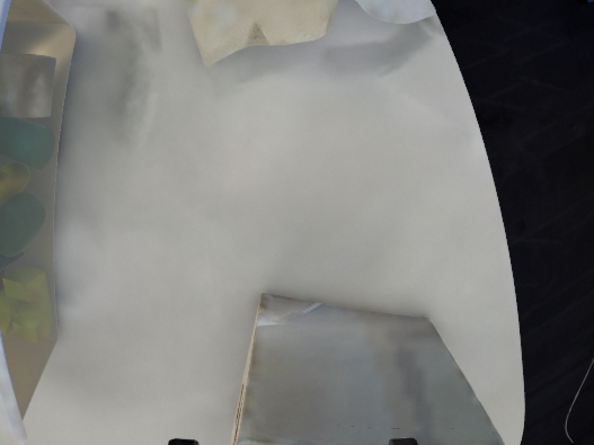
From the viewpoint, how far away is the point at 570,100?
94.7cm

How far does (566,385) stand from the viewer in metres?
1.305

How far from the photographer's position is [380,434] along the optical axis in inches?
6.29

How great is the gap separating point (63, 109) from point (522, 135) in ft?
3.801

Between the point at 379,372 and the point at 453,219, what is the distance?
128 mm

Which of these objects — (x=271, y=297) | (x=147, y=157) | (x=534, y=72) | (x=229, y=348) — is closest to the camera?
(x=147, y=157)

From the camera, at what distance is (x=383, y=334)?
0.255 metres

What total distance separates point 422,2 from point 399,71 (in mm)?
52

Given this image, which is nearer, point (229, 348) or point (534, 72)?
point (229, 348)

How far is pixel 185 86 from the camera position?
0.773 feet

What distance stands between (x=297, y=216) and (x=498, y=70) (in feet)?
3.248

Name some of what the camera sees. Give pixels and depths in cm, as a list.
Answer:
- plastic bin (14, 117): 16.7 cm

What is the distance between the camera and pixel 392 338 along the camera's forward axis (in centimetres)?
25.1

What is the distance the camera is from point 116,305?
0.285 meters

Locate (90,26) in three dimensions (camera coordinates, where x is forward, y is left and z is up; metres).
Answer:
(0.219, 0.153, 0.142)

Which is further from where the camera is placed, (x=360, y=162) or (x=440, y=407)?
(x=360, y=162)

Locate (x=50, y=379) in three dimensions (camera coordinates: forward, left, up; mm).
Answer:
(313, 259, -171)

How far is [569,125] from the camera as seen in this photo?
0.971 meters
